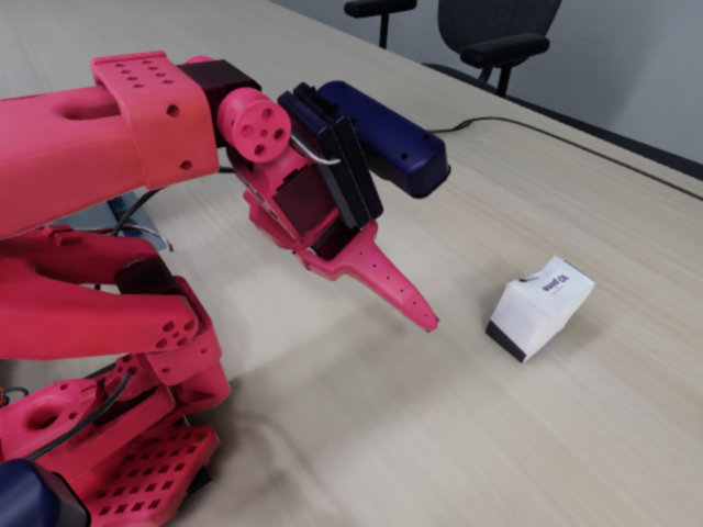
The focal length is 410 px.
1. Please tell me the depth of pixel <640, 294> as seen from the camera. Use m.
about 0.377 metres
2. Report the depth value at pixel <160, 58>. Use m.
about 0.167 metres
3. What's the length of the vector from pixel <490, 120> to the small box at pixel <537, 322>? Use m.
about 0.447 metres
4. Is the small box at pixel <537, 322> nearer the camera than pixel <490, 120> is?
yes
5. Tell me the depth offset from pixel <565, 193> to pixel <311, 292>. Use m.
about -0.119 metres
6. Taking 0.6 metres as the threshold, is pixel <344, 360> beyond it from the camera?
no
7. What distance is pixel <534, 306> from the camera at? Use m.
about 0.287 metres
